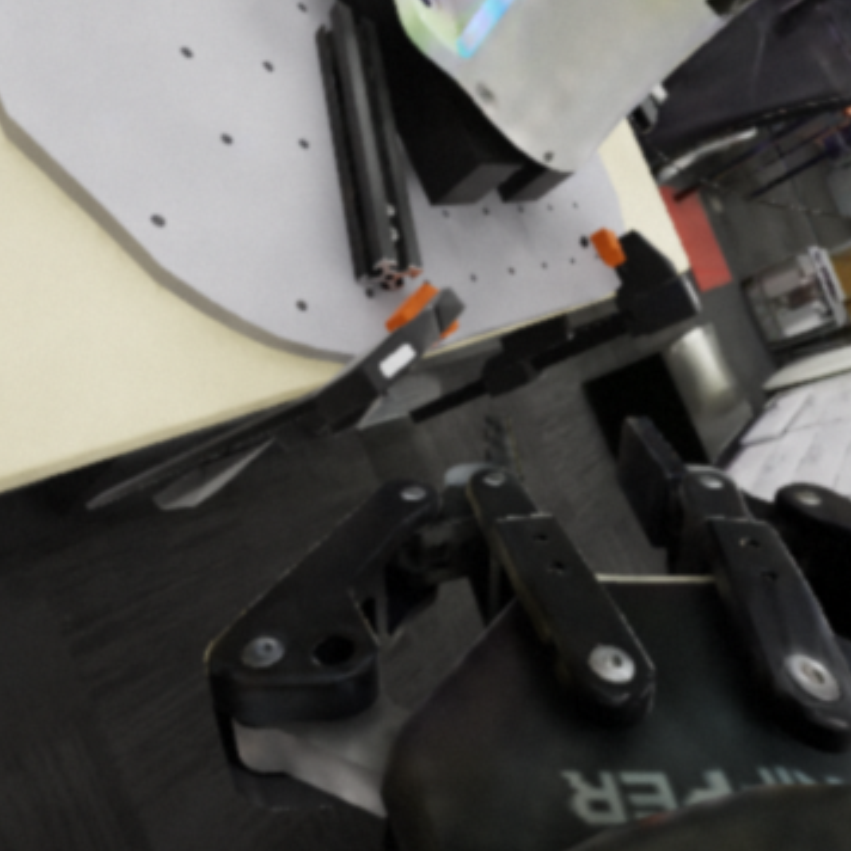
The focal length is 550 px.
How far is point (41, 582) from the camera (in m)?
0.779
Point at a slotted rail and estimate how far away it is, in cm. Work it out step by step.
Position in the image: (366, 92)
Edges: (344, 5), (391, 291)
Size in the image = sqrt((391 - 344)**2 + (291 - 5)**2) = 290 px
Physical size ~ 15.5 cm
Depth = focal length * physical size / size in the image = 550 * 15.5 / 290 = 29.4 cm
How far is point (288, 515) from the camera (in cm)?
104.8
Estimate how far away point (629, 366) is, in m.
1.727
